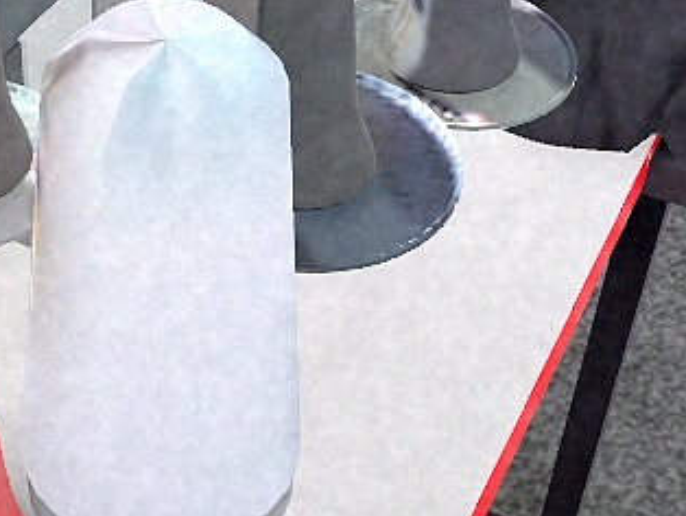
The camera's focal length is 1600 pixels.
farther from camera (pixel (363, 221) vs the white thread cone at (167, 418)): Pixel (363, 221).
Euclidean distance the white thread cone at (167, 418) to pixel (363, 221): 200 millimetres.
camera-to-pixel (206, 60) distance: 414 millimetres.
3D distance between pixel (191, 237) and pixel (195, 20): 58 millimetres.
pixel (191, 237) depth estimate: 421 millimetres.
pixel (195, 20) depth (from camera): 427 millimetres.
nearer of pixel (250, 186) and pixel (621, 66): Pixel (250, 186).
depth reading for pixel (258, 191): 426 millimetres.
